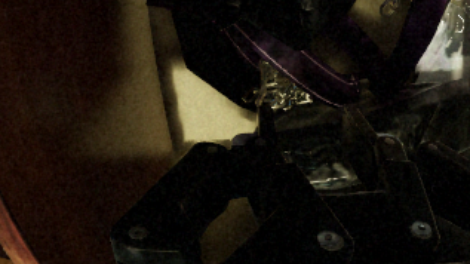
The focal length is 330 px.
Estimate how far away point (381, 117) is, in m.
0.193
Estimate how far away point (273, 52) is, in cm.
20.5
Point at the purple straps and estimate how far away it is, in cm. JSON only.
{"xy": [316, 76], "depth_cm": 20.6}
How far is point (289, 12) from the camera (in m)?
0.189
